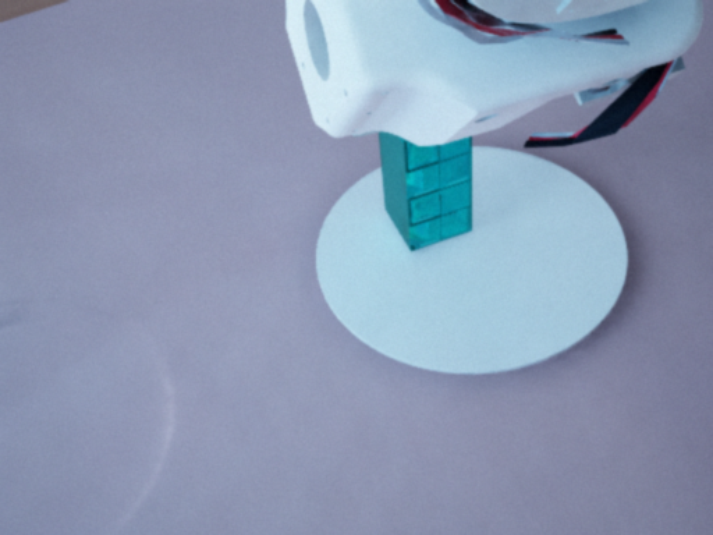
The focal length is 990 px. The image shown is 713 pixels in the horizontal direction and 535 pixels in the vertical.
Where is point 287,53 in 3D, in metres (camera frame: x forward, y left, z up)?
(0.365, 0.026, 0.079)

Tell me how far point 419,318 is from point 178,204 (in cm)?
9.2

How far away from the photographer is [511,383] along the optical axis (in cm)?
25.5

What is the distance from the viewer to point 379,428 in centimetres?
24.9

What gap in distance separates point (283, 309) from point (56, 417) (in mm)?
67

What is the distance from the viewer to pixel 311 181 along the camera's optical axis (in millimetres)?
315

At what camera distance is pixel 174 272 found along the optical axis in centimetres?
29.2

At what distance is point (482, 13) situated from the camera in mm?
115

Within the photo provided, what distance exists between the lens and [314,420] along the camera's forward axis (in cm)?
25.2

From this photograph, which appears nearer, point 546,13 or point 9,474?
point 546,13

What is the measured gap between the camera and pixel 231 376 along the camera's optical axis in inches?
10.39

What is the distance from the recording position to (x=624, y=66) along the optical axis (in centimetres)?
16.9

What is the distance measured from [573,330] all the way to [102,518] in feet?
0.422

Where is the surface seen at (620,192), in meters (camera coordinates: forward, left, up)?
(0.300, -0.080, 0.023)

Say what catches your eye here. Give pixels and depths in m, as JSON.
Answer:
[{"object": "white circle", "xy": [541, 280], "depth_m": 0.274}]

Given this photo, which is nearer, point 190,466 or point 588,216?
point 190,466

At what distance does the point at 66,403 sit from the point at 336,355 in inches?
2.87

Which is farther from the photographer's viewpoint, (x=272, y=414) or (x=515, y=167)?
(x=515, y=167)
